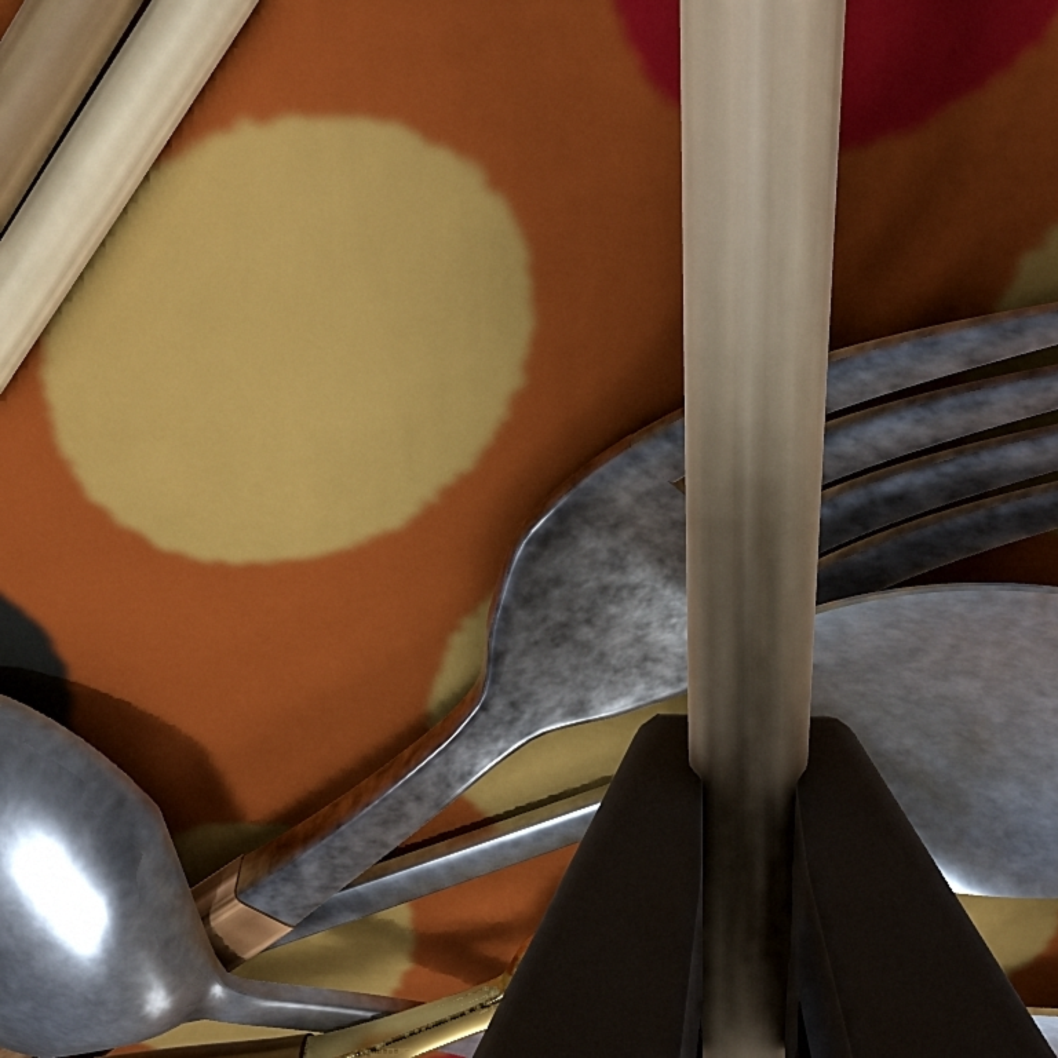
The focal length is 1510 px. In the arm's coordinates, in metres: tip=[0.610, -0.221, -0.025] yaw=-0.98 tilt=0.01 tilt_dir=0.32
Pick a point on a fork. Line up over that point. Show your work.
Fork: at (601, 565)
Going straight down, the gripper lands at: (732, 430)
Offset right in the picture ≈ -0.011 m
Offset up in the picture ≈ -0.011 m
Picture right, in the arm's axes = (cos(yaw), sin(yaw)) = (cos(-0.98), sin(-0.98)) = (0.557, -0.830)
Picture up, in the arm's axes = (-sin(yaw), cos(yaw)) = (0.830, 0.557)
Move = offset right × picture right + offset up × picture up = -0.011 × (0.557, -0.830) + (-0.011) × (0.830, 0.557) = (-0.015, 0.003) m
Goal = tip + move = (0.610, -0.221) + (-0.015, 0.003) = (0.595, -0.218) m
Distance to move = √((-0.015)² + 0.003²) = 0.015 m
Lined up to begin with (within 0.02 m)? 0.015 < 0.02, so yes
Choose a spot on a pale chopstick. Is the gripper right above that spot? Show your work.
Pale chopstick: at (121, 123)
Going straight down, the gripper lands at: (732, 430)
Offset right in the picture ≈ -0.041 m
Offset up in the picture ≈ 0.027 m
Picture right, in the arm's axes = (cos(yaw), sin(yaw)) = (cos(-0.98), sin(-0.98)) = (0.557, -0.830)
Picture up, in the arm's axes = (-sin(yaw), cos(yaw)) = (0.830, 0.557)
Move = offset right × picture right + offset up × picture up = -0.041 × (0.557, -0.830) + 0.027 × (0.830, 0.557) = (0.000, 0.049) m
Goal = tip + move = (0.610, -0.221) + (0.000, 0.049) = (0.610, -0.172) m
Distance to move = √(0.000² + 0.049²) = 0.049 m
Lined up (within 0.02 m)? 0.049 ≥ 0.02, so no
